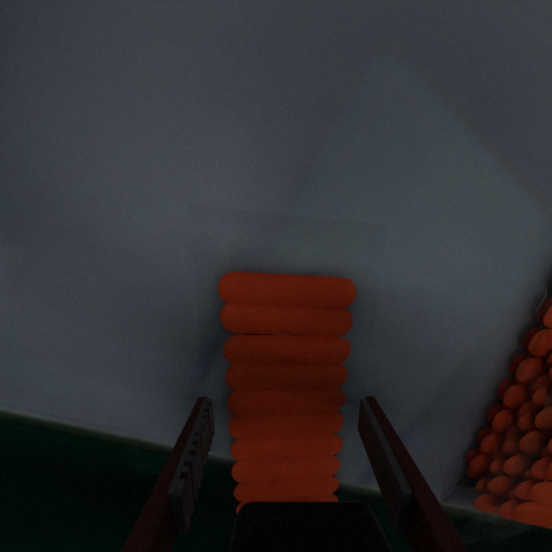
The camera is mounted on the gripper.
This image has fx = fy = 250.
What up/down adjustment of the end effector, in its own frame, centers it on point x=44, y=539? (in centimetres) Down: 11.4 centimetres.
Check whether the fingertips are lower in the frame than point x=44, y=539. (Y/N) N.
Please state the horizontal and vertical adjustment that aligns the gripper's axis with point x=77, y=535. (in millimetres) Left: 135 millimetres, then down: 110 millimetres.
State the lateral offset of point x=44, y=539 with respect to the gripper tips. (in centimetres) Left: 15.8 centimetres.
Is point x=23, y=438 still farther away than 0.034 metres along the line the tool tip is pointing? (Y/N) N.
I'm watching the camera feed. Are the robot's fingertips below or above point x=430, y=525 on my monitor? Above.
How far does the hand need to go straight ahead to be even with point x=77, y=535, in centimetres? 1.4 centimetres.
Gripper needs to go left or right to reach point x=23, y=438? Left.
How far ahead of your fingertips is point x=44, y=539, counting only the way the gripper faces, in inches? 0.6 inches.
